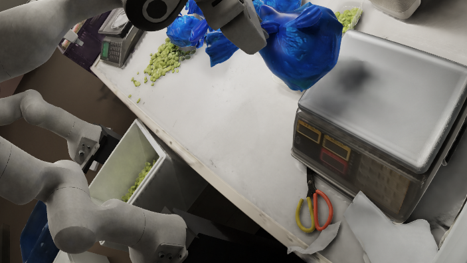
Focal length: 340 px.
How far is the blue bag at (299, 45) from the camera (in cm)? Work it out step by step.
True span ≈ 16.9 cm
Opposite edges: (298, 90), (301, 6)
Apparent span = √((301 − 298)² + (90 − 6)²) = 84 px
Depth = focal length × true span ÷ apparent span = 340 × 16.9 ÷ 84 = 68.4 cm
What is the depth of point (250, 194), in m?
0.846
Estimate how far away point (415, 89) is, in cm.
60.9
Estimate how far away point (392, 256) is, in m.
0.559
